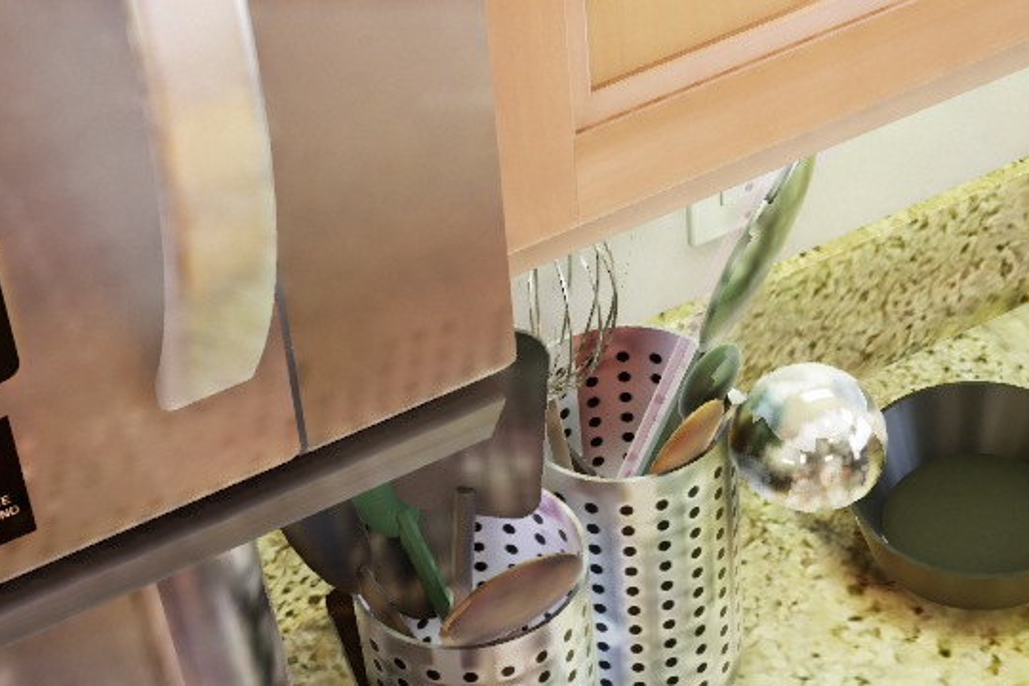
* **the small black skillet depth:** 1.61 meters
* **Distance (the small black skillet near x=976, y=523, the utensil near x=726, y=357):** 0.29 meters
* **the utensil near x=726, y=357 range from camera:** 1.38 meters
